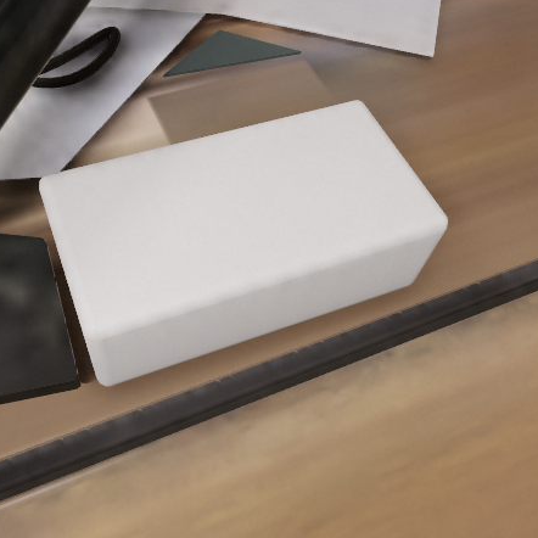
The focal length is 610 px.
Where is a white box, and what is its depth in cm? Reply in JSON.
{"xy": [289, 208], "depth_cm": 22.4}
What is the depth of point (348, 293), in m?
0.24
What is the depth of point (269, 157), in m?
0.24
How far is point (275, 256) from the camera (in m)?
0.21
